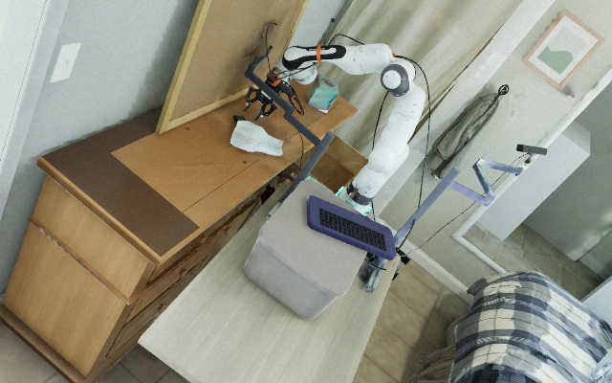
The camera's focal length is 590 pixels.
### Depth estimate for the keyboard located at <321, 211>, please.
2.17 m

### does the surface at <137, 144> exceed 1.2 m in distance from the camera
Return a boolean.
true

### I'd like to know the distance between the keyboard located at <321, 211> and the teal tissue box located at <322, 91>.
0.92 m

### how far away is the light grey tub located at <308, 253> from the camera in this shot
2.00 m

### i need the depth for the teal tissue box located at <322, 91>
2.90 m

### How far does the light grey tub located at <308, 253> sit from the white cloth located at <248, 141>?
0.61 m

